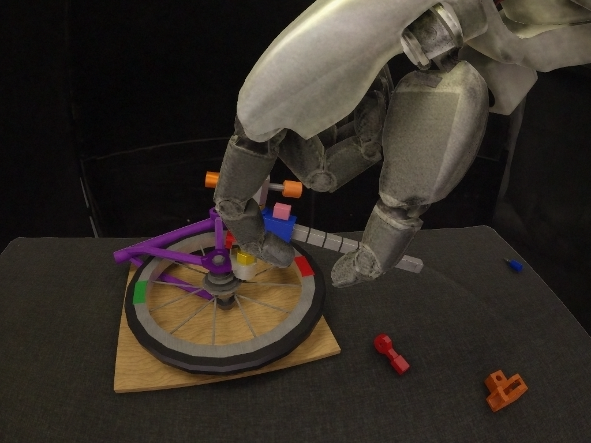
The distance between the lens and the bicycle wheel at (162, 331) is 0.305 m.
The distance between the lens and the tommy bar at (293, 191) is 0.333 m.
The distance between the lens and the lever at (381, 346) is 0.349 m.
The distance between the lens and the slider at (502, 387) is 0.257 m.
